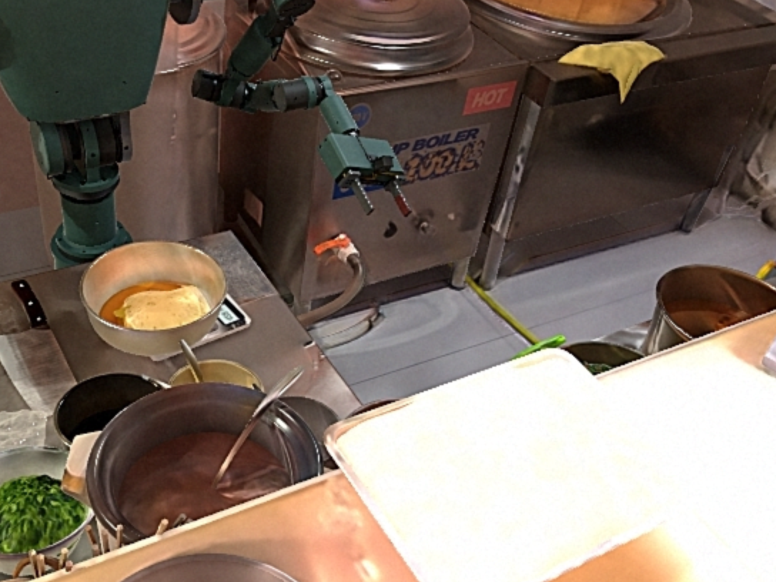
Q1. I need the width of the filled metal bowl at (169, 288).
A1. about 0.22 m

